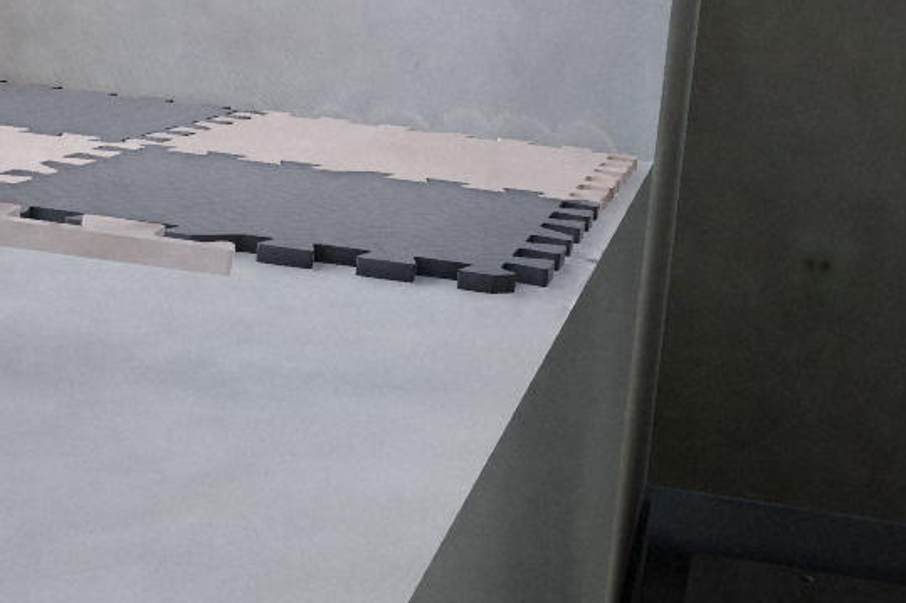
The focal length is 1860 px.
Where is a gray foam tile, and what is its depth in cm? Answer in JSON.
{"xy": [264, 204], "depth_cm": 96.2}
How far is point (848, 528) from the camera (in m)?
2.127
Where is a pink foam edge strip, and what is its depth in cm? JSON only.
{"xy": [136, 235], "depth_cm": 58.8}
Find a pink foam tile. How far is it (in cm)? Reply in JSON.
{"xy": [321, 145], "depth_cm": 124.6}
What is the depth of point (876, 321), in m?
2.112
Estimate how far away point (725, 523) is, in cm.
215.6
